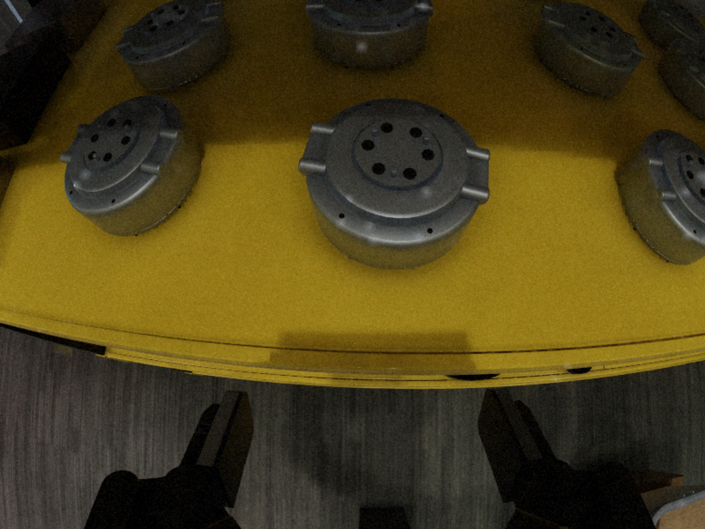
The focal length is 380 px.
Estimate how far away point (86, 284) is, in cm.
21.0
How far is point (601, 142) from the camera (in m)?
0.236
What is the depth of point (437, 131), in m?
0.186
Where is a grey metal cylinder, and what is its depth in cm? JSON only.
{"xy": [389, 168], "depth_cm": 17.6}
